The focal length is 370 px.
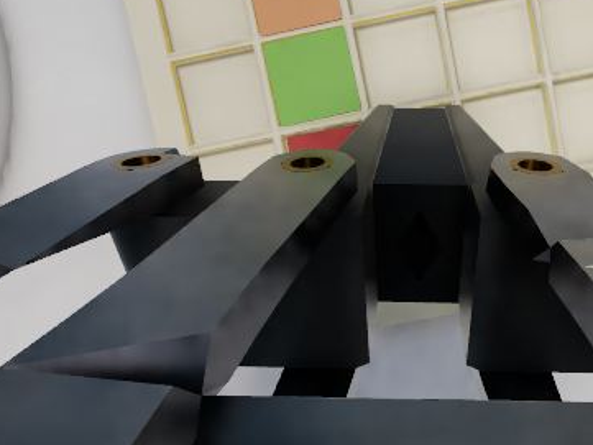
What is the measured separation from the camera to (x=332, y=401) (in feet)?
0.073

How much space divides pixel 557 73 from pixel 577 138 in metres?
0.021

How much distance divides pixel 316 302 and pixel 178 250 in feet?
0.072

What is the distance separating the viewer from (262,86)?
0.125m

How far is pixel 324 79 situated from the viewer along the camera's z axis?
0.118m

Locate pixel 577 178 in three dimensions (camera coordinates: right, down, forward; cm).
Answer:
(3.0, -0.5, 3.2)

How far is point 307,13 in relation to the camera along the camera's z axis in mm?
118

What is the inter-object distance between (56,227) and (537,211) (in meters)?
0.042

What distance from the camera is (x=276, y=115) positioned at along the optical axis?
126 millimetres

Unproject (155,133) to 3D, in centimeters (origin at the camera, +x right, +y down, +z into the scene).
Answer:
(-4.0, -2.9, 13.8)

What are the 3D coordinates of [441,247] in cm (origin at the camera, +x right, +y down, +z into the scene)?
(2.3, 0.4, 5.5)

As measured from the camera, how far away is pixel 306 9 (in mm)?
118

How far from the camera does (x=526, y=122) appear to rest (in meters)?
0.101

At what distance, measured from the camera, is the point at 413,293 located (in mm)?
59

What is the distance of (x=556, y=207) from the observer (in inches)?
1.11

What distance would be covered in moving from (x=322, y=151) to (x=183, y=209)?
0.017 meters
